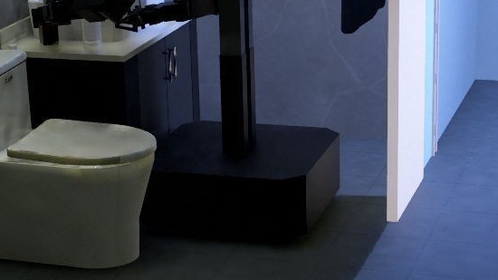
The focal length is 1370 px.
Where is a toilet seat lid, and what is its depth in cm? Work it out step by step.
Position in the image: (75, 149)
Edges: (22, 137), (154, 150)
Apparent size = sqrt((154 - 22)^2 + (150 - 137)^2) = 133 px
Actual size ≈ 44.9 cm
Depth = focal length * actual size / apparent size = 1370 * 44.9 / 133 = 462.5 cm
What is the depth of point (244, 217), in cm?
457.8
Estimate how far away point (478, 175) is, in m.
5.229
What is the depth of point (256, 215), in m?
4.562
